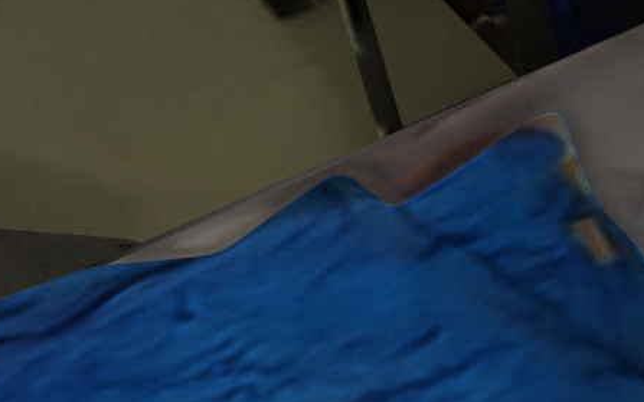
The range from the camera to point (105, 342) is 13.9 in.
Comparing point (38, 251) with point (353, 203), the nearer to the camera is point (353, 203).
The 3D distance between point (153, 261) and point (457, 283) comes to 3.0 in.
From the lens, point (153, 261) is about 14.7 in away.
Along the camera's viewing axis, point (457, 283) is 13.3 in out.
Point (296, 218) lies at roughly 14.6 in from the camera.
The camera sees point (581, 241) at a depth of 13.3 in.
